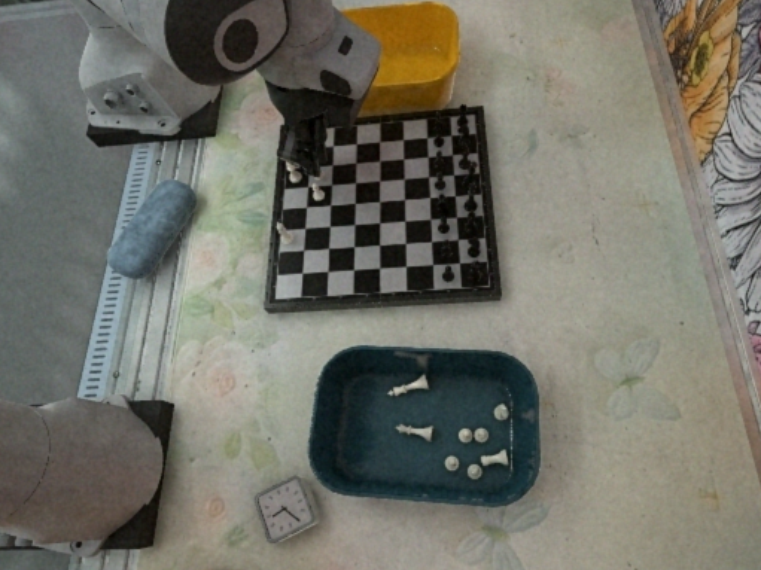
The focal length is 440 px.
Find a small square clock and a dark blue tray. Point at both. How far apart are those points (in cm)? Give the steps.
Small square clock: pixel (282, 502), depth ≈ 49.5 cm
Dark blue tray: pixel (346, 445), depth ≈ 52.7 cm
Offset in the image plane ≈ 8.9 cm
Depth offset = 52.7 - 49.5 = 3.2 cm
Total distance = sqrt(offset in the image plane^2 + depth offset^2) = sqrt(8.9^2 + 3.2^2) = 9.5 cm
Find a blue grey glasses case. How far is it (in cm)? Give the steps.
Pixel: (154, 232)
Edges: (120, 274), (186, 183)
Size in the image = sqrt((186 - 120)^2 + (274 - 183)^2) = 112 px
Physical size ≈ 16.3 cm
Depth = focal length * physical size / size in the image = 440 * 16.3 / 112 = 64.0 cm
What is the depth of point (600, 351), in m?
0.537
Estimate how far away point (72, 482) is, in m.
0.417
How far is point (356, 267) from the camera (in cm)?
58.9
